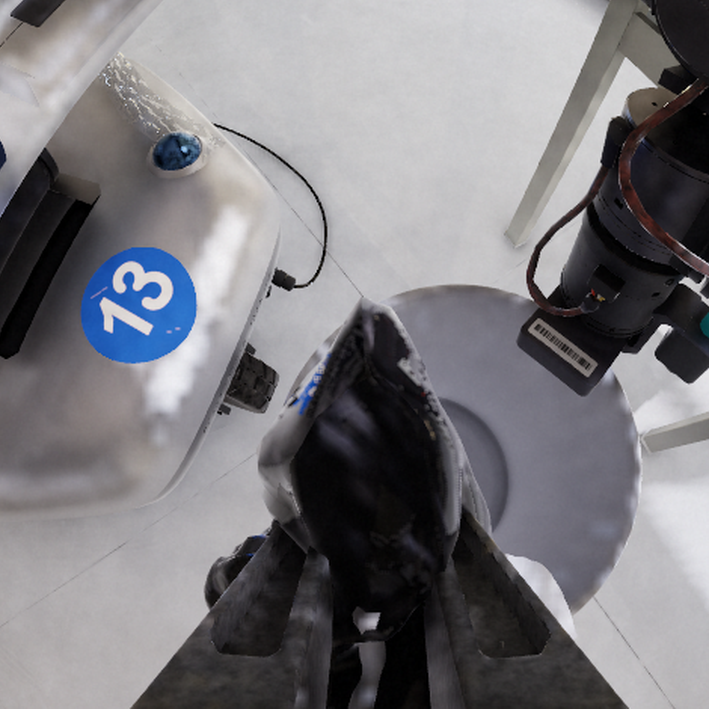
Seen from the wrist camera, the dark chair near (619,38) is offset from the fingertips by 196 mm to the right.
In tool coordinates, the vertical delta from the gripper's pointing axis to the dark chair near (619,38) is 223 mm up.
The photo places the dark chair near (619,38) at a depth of 308 mm.
